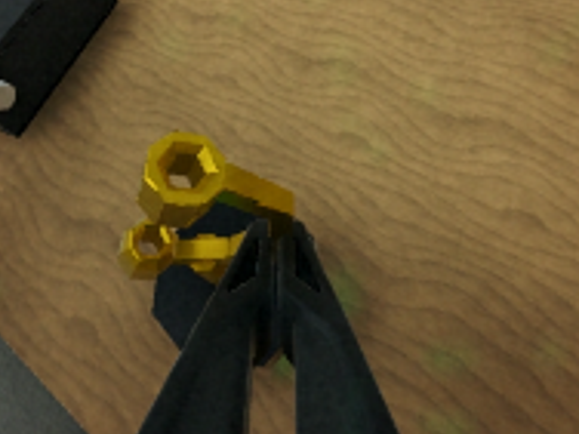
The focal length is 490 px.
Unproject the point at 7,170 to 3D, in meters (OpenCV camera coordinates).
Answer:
(-0.122, -0.023, 0.210)

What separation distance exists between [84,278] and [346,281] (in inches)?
3.75

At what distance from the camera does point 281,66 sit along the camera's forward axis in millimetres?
201

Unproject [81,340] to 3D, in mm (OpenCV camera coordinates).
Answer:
(-71, 38, 179)

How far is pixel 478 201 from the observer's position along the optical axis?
16.7 cm

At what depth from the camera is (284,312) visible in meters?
0.09

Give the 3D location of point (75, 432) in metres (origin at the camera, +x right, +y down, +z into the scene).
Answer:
(-0.083, 0.078, 0.210)

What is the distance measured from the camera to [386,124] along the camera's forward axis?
0.18 metres

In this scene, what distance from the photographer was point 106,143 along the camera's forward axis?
205mm

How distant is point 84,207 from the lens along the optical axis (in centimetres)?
19.7

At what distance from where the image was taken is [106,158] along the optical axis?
20.3 centimetres

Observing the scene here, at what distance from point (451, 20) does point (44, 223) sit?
0.606ft

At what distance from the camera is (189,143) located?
0.247ft

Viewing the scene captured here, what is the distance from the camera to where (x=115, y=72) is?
21.8 centimetres
